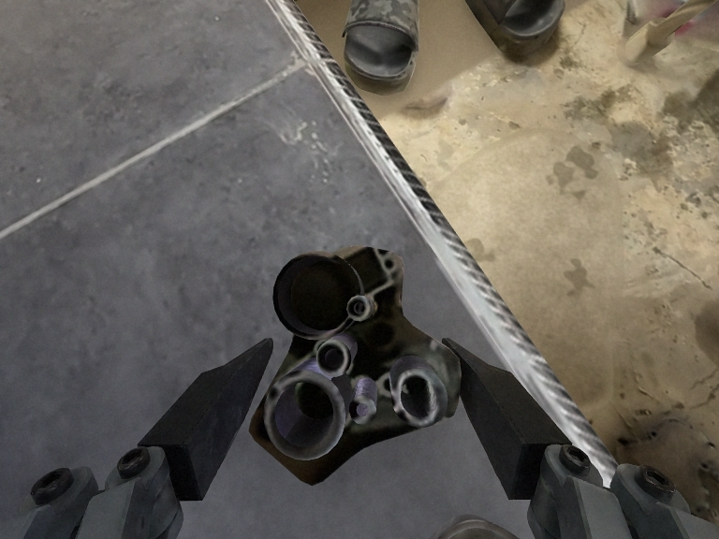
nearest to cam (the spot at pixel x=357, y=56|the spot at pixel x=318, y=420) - The spot at pixel x=318, y=420
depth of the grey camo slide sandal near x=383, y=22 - 336 millimetres
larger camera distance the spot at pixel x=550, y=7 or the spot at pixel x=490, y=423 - The spot at pixel x=550, y=7
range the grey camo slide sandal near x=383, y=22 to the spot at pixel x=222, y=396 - 466 millimetres
